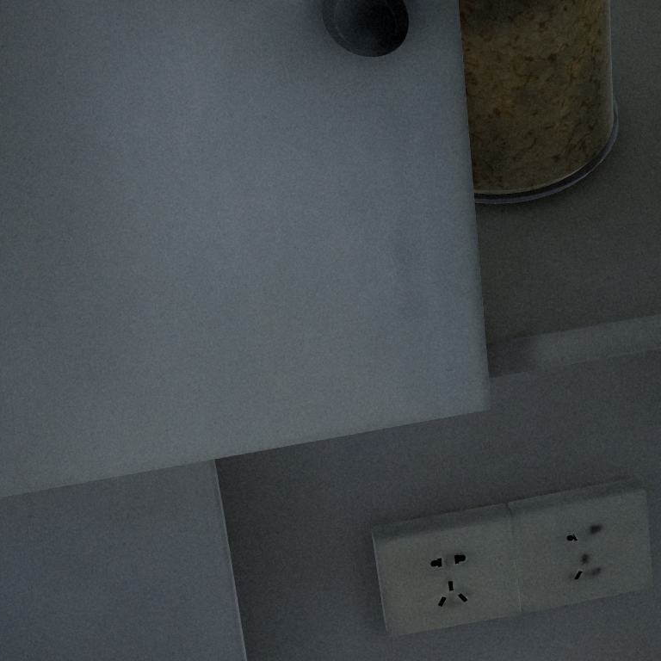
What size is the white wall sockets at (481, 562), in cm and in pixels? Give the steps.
Actual size ~ 17.0 cm
Opposite edges: (378, 582), (648, 532)
Size in the image = sqrt((648 - 378)**2 + (582 - 532)**2) = 275 px
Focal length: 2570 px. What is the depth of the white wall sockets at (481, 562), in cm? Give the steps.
Distance = focal length * actual size / size in the image = 2570 * 17.0 / 275 = 158.9 cm
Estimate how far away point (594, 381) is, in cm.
152.9
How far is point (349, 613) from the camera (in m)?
1.625
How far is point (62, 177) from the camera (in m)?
0.905
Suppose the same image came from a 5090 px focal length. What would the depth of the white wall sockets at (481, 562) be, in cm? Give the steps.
Distance = focal length * actual size / size in the image = 5090 * 17.0 / 275 = 314.7 cm
